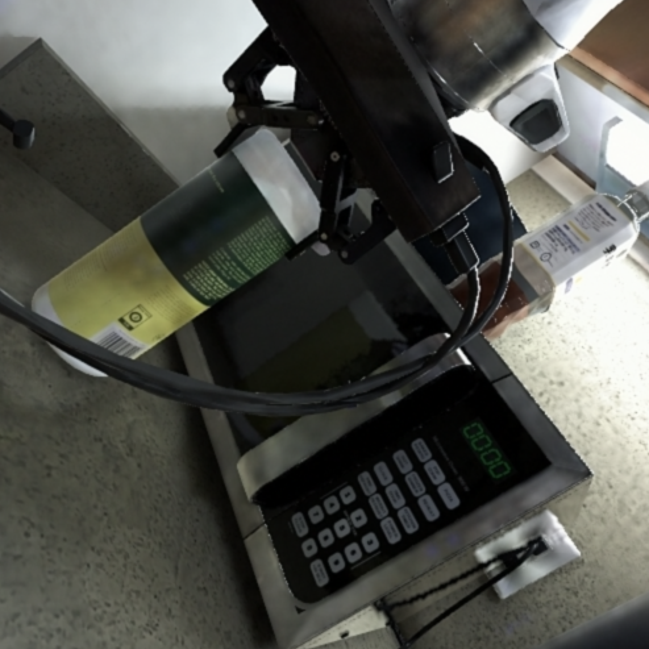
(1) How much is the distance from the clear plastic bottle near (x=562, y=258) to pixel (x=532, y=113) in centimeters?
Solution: about 21cm
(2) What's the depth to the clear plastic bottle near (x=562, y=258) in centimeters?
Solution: about 44cm
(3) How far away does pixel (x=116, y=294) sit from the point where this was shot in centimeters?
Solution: about 35cm
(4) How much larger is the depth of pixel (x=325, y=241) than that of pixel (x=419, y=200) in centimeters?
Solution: about 14cm
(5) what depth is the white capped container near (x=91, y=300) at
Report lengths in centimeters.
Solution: about 35cm
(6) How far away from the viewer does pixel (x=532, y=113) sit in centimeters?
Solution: about 26cm
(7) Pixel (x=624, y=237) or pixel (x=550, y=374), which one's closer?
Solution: pixel (x=624, y=237)
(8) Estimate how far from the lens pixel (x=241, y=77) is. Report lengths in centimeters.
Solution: about 32cm
